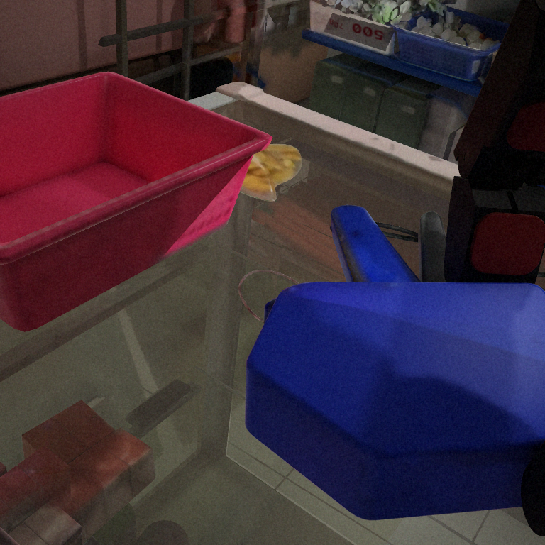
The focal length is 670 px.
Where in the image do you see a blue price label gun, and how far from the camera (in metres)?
(387, 375), 0.270 metres

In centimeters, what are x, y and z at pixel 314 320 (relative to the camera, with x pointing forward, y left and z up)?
(29.5, -1.9, -2.1)

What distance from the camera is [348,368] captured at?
0.27 m

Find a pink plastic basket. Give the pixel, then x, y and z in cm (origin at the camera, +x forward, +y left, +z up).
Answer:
(134,197), at (42.8, 8.9, 4.8)

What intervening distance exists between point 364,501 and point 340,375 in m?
0.05

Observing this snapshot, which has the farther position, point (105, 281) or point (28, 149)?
point (28, 149)

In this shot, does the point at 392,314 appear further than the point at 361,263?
No

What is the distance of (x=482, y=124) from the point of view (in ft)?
0.99

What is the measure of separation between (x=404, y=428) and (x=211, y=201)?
1.014 ft

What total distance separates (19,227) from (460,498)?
39.4 cm

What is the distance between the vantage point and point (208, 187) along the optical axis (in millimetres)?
505

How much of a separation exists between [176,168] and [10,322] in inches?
8.61

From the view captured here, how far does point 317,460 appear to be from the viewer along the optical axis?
0.27 meters

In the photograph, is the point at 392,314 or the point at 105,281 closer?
the point at 392,314

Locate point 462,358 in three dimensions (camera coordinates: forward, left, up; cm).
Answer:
(27.8, -7.9, -3.6)

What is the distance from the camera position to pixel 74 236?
0.41 meters

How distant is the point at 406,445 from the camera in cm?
24.2

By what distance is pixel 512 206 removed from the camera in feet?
1.04

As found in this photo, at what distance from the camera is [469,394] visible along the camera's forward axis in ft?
0.86
